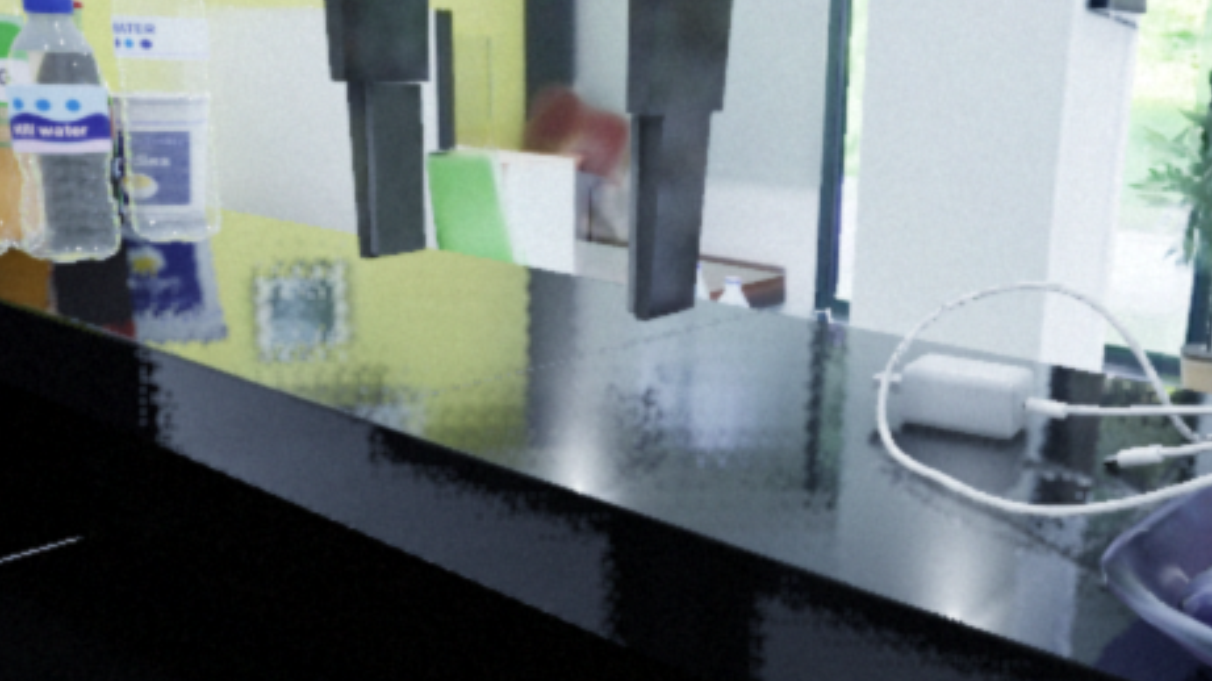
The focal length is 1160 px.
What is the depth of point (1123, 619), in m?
0.349
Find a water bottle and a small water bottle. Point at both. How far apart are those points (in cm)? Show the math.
Water bottle: at (156, 153), depth ≈ 89.3 cm
Small water bottle: at (77, 172), depth ≈ 81.4 cm
Difference across the image ≈ 3.0 cm
Depth difference = 89.3 − 81.4 = 7.9 cm
Total distance = √(difference across the image² + depth difference²) = √(3.0² + 7.9²) = 8.5 cm
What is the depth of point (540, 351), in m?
0.634
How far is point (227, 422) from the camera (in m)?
0.576
